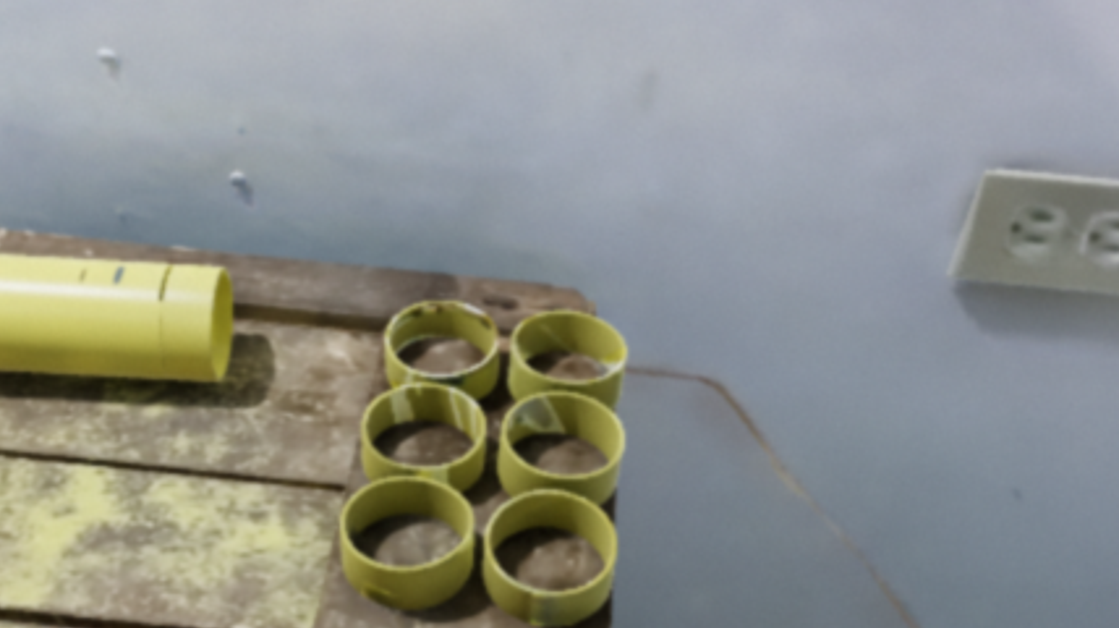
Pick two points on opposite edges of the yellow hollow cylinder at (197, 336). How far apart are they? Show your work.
True span ≈ 5.0 cm
Edges: (197, 266), (197, 381)
Apparent span = 381 - 266 = 115 px
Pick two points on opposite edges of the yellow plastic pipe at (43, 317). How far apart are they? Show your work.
True span ≈ 5.0 cm
Edges: (41, 371), (47, 256)
Apparent span = √((47 - 41)² + (371 - 256)²) = 115 px
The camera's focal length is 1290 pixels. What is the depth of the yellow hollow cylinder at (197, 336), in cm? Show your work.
Distance from the camera = focal length · true span / apparent span = 1290 · 5.0 / 115 = 56.1 cm
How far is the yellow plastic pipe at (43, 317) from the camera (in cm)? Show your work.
Distance from the camera = focal length · true span / apparent span = 1290 · 5.0 / 115 = 56.1 cm
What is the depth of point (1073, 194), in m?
0.668
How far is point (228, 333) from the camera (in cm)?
60.4
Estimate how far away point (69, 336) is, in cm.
55.5
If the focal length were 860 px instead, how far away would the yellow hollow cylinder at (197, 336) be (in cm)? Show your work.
Distance from the camera = focal length · true span / apparent span = 860 · 5.0 / 115 = 37.4 cm
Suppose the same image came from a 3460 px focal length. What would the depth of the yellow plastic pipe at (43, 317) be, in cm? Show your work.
Distance from the camera = focal length · true span / apparent span = 3460 · 5.0 / 115 = 150.4 cm
